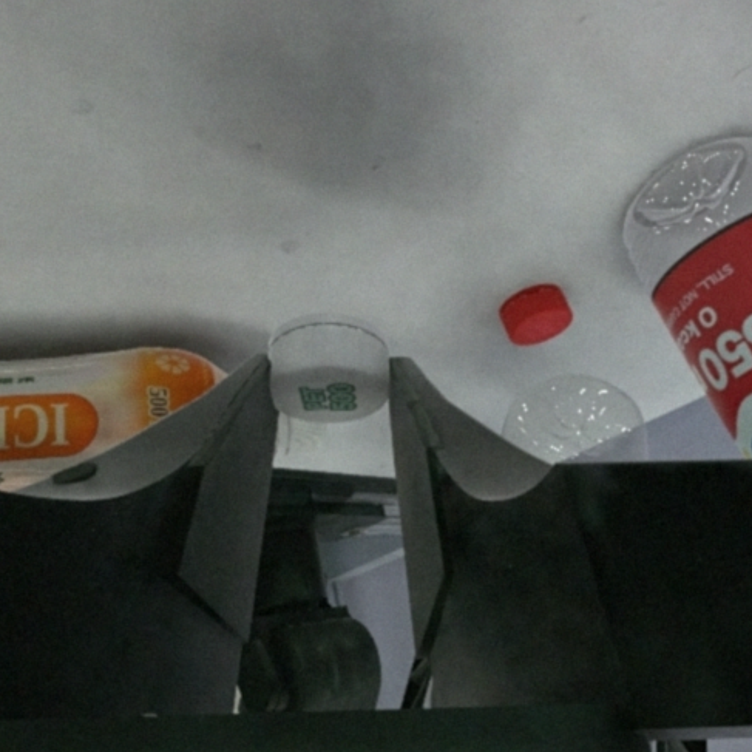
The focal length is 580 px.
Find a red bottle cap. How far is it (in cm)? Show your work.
Location: (535, 320)
Endpoints: (505, 329), (566, 299)
Size in pixels = sqrt((566 - 505)^2 + (329 - 299)^2) = 68 px
True size: about 3.1 cm
Depth = focal length * true size / size in pixels = 580 * 3.1 / 68 = 26.4 cm
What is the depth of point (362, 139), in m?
0.172
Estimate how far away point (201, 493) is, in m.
0.080
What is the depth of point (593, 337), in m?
0.325
